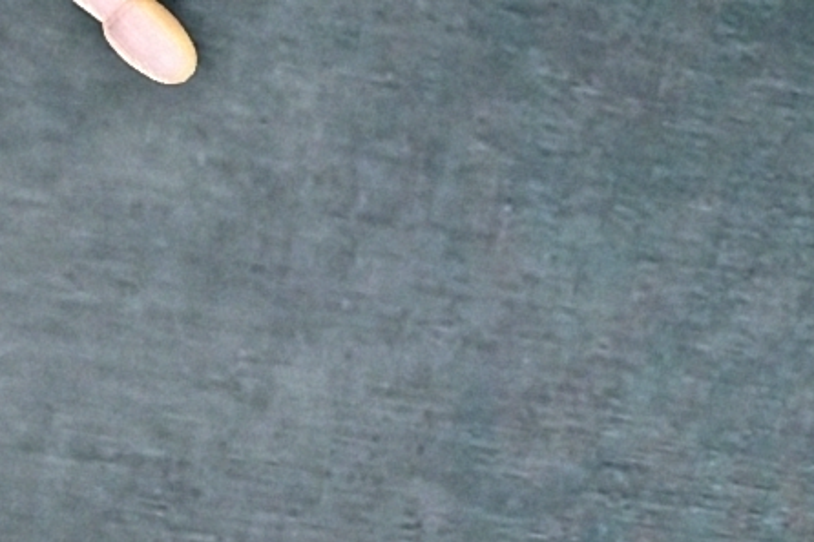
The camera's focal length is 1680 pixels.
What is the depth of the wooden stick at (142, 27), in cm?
34.1
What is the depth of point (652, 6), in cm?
35.2
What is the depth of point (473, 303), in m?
0.372
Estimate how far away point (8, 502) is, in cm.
38.4
